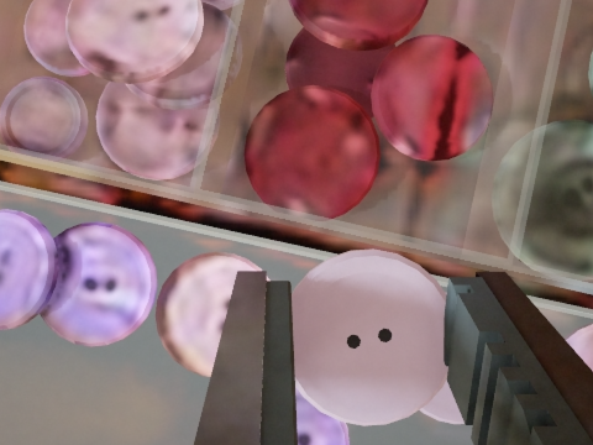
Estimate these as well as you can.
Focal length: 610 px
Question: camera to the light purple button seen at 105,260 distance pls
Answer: Depth: 11.3 centimeters.

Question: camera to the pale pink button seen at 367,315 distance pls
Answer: Depth: 7.6 centimeters.

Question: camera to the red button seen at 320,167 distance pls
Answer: Depth: 11.3 centimeters.

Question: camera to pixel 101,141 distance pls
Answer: Depth: 11.5 centimeters.

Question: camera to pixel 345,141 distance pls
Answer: Depth: 11.2 centimeters.

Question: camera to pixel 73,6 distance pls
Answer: Depth: 11.1 centimeters.

